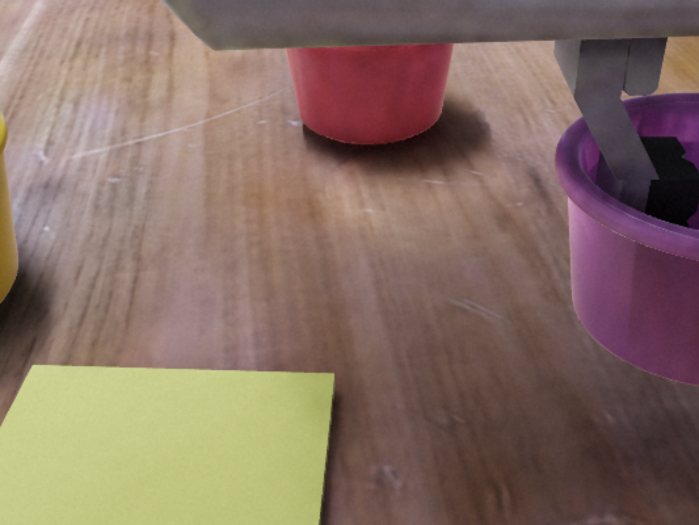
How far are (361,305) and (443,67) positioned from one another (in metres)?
0.108

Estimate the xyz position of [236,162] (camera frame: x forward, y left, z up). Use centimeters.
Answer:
(30.8, 4.0, 3.6)

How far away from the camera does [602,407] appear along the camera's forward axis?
0.680 feet

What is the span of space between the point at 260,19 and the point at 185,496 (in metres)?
0.102

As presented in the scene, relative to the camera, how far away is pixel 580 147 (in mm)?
172

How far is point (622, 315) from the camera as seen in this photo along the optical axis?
164 millimetres

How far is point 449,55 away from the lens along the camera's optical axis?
306 mm

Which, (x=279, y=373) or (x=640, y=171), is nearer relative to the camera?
(x=640, y=171)

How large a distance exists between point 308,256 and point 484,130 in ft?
0.331

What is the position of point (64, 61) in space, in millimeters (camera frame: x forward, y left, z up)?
(388, 129, 91)

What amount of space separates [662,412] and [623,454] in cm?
1.8

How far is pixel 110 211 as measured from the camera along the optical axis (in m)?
0.283

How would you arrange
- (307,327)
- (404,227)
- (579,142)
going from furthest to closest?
(404,227) > (307,327) > (579,142)

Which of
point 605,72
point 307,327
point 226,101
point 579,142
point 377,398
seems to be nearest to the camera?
point 605,72

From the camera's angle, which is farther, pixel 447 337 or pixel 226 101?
pixel 226 101

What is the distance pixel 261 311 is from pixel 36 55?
22.3 centimetres

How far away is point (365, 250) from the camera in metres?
0.262

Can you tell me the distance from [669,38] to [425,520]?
0.948ft

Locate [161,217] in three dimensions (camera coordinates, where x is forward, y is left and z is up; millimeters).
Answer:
(280, 61, 15)

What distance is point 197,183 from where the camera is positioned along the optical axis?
0.974ft

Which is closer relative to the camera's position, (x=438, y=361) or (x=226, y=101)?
(x=438, y=361)

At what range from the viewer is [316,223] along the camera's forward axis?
275mm

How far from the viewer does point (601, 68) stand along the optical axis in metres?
0.144
